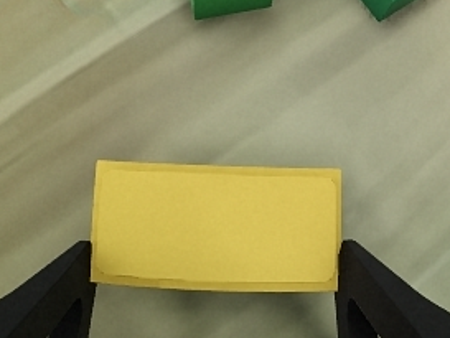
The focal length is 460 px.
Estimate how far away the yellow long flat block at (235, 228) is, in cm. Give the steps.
Real span ≈ 6.1 cm
Edge pixels: (92, 223), (340, 232)
Apparent span = √((340 − 92)² + (232 − 223)²) = 248 px
Depth = focal length × real span / apparent span = 460 × 6.1 / 248 = 11.3 cm
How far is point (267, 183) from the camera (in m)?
0.109
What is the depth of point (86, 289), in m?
0.104
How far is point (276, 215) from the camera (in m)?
0.107
